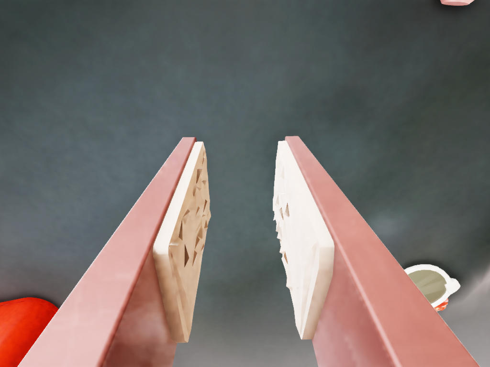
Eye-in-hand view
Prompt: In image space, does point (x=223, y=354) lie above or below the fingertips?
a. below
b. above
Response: a

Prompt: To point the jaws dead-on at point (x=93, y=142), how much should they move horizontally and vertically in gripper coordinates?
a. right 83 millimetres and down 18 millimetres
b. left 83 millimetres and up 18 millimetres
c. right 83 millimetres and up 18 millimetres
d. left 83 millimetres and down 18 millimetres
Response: d

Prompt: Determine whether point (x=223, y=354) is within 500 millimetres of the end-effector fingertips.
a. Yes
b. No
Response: a

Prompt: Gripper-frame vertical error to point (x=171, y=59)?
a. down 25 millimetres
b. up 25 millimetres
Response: b

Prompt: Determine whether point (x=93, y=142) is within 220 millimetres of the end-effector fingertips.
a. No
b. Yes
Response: b

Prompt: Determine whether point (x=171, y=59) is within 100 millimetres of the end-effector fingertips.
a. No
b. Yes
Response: b

